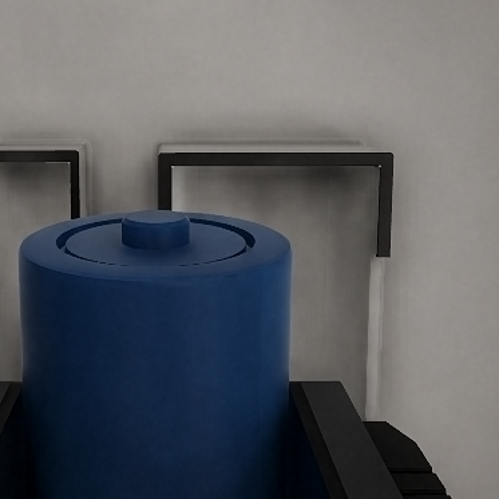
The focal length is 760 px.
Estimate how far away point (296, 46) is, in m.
0.142
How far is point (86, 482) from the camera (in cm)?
8.1
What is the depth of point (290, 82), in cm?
14.3
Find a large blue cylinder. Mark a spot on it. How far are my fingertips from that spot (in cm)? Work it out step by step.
Where the fingertips would meet: pixel (155, 476), depth: about 9.2 cm
Large blue cylinder: pixel (121, 479), depth: about 8.0 cm
Ahead = object depth - fingertip depth = 8.0 - 9.2 = -1.2 cm
Right of the fingertips: about -0.3 cm
Down from the fingertips: about -0.4 cm
Distance = sqrt(ahead^2 + right^2 + down^2) = sqrt((-1.2)^2 + (-0.3)^2 + (-0.4)^2) = 1.3 cm
